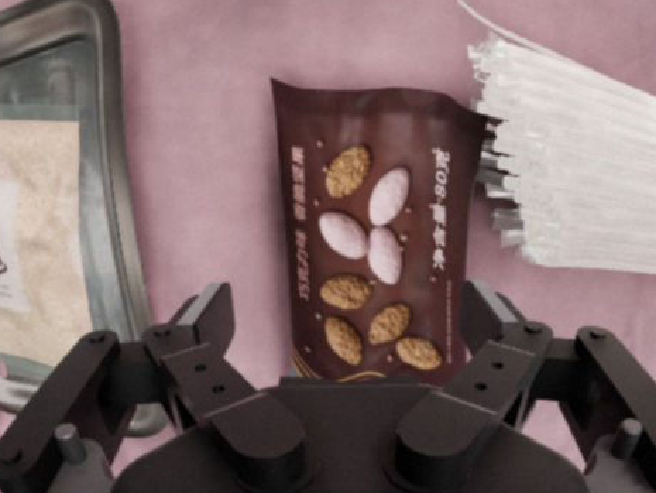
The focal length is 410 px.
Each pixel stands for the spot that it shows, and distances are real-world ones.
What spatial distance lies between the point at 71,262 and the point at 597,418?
0.765ft

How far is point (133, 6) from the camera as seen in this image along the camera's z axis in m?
0.166

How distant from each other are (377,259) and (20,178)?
18.9cm

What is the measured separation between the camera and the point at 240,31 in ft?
0.559

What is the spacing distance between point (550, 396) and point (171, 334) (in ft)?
0.347

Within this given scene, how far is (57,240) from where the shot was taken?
184 millimetres

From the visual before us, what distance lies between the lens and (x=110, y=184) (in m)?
0.173

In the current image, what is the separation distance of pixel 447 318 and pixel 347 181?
0.249ft

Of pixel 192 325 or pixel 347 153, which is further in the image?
pixel 347 153

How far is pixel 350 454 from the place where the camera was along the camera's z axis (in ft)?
0.211

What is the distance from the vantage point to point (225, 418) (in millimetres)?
61

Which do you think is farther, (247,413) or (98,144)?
(98,144)

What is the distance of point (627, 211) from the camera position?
13.5 cm

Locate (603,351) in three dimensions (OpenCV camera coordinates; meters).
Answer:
(0.070, 0.027, 0.086)

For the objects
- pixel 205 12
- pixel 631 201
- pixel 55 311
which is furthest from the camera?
pixel 55 311

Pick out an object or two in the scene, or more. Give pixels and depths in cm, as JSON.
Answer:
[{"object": "clear snack bag", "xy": [30, 147], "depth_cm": 17.0}]

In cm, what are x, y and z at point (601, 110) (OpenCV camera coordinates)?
(10.6, -5.2, 12.8)

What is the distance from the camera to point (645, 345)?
209 mm
